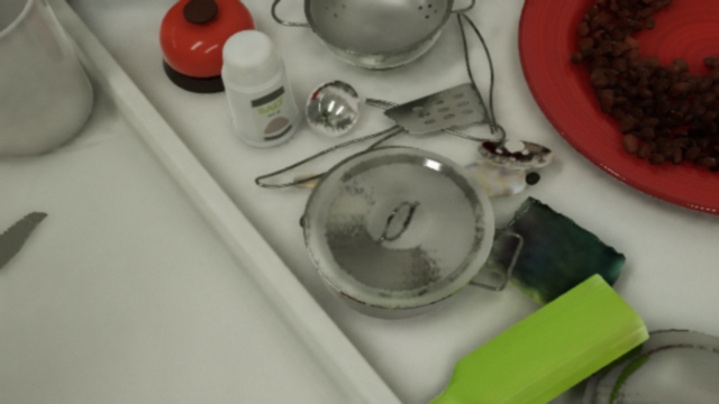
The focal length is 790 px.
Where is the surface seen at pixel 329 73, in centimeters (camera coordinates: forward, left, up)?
(53.4, 2.0, 8.7)

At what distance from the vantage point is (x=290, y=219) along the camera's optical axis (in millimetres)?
473

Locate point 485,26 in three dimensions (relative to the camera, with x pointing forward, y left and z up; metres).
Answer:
(0.548, -0.088, 0.122)

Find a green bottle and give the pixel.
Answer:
(573,356)

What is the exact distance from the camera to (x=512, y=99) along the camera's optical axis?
0.511 meters

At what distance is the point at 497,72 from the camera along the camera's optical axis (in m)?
0.524

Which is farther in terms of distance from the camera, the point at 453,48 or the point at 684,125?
the point at 453,48

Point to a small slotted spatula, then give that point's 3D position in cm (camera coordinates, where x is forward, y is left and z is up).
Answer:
(418, 125), at (49.4, -3.7, 4.8)

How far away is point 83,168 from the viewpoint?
1.632 ft

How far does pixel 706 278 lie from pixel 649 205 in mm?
53

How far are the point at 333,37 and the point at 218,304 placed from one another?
0.203 metres

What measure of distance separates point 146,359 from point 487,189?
21.7 centimetres

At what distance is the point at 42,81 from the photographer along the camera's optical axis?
0.467 meters

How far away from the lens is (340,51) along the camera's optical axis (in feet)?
1.635

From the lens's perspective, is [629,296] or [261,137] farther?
[261,137]

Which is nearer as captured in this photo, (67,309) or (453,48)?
(67,309)

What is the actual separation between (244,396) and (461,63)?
263mm

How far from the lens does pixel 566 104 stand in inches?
18.90

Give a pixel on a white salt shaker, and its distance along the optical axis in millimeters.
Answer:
(253, 63), 448 millimeters

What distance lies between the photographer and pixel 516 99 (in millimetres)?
511
